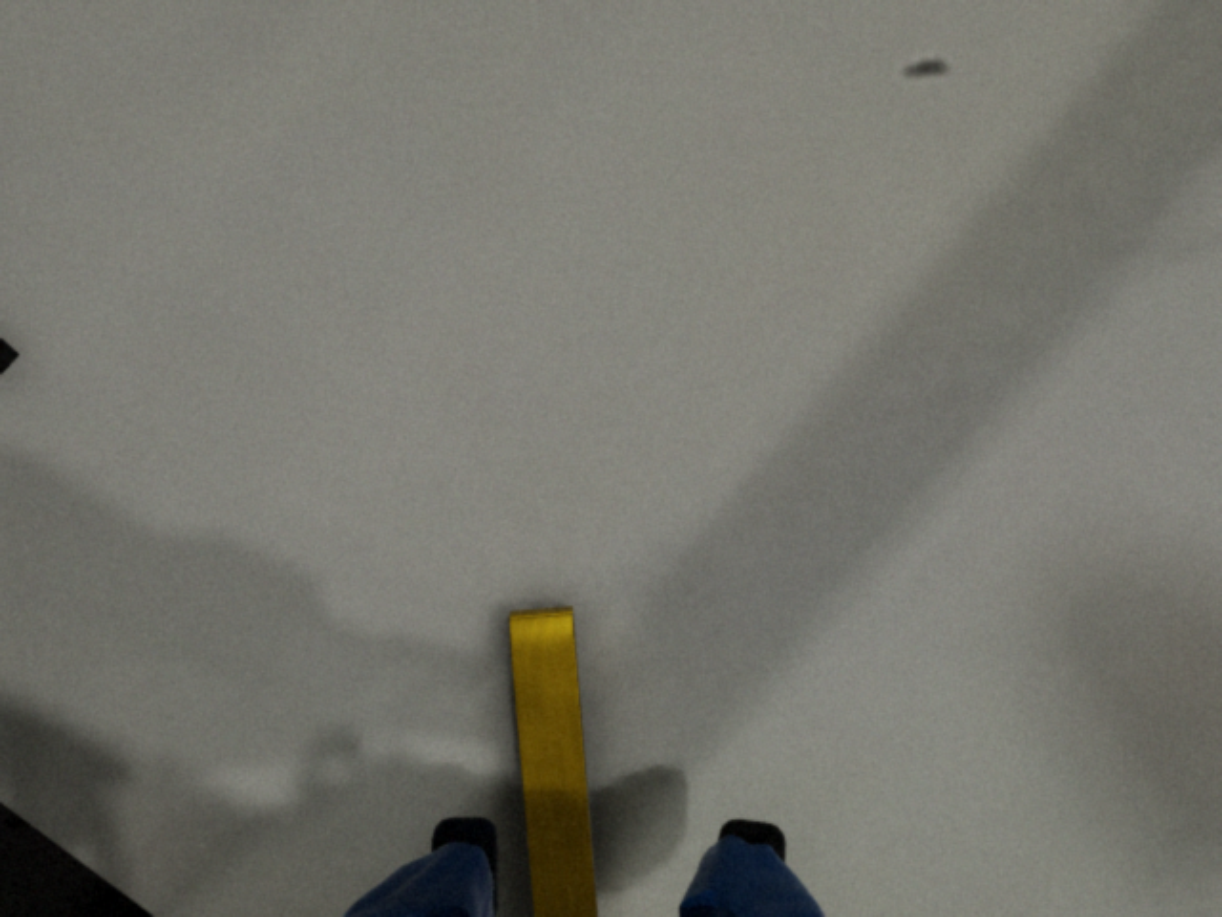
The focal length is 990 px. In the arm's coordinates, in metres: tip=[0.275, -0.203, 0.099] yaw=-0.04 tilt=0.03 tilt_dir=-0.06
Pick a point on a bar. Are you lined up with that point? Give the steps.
Bar: at (548, 658)
Where the gripper would land: (591, 753)
Offset right in the picture ≈ -0.009 m
Offset up in the picture ≈ 0.024 m
Picture right, in the arm's axes = (cos(yaw), sin(yaw)) = (cos(-0.04), sin(-0.04)) = (0.999, -0.040)
Picture up, in the arm's axes = (-sin(yaw), cos(yaw)) = (0.040, 0.999)
Move = offset right × picture right + offset up × picture up = -0.009 × (0.999, -0.040) + 0.024 × (0.040, 0.999) = (-0.008, 0.024) m
New position = tip + move = (0.275, -0.203) + (-0.008, 0.024) = (0.267, -0.179) m
Length of the move = √((-0.008)² + 0.024²) = 0.025 m
Lined up (within 0.02 m)? 0.025 ≥ 0.02, so no
